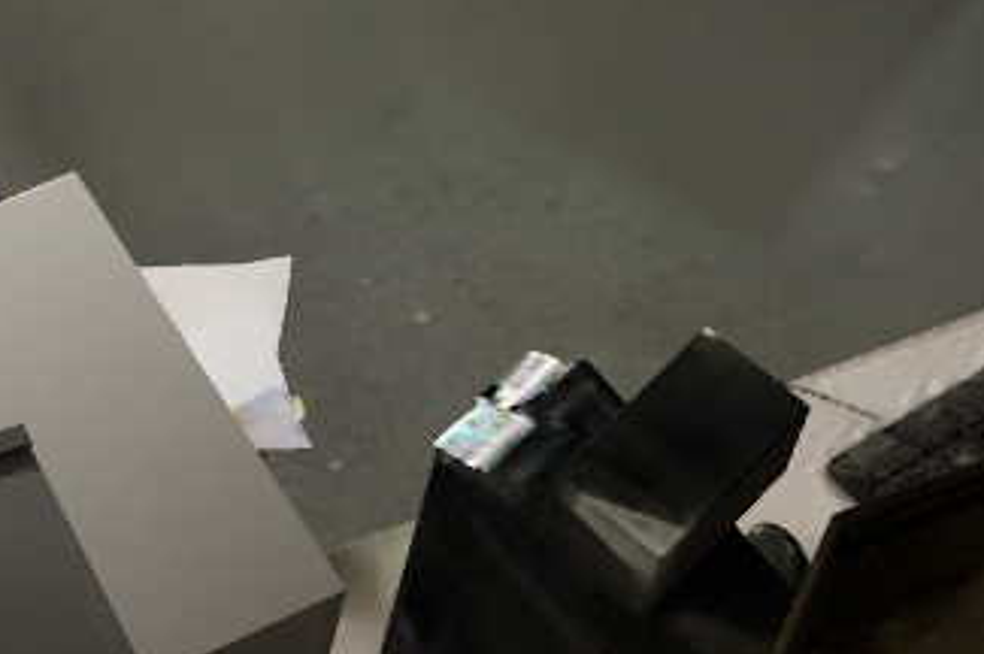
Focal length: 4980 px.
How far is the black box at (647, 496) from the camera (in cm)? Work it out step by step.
Real size ≈ 25.9 cm
Opposite edges: (578, 569), (768, 372)
Size in pixels = √((768 - 578)² + (569 - 372)²) = 274 px
Distance from the camera = focal length × real size / size in pixels = 4980 × 25.9 / 274 = 470.7 cm
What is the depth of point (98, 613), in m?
3.525
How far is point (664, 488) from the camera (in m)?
4.638
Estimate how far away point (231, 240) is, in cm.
621.6
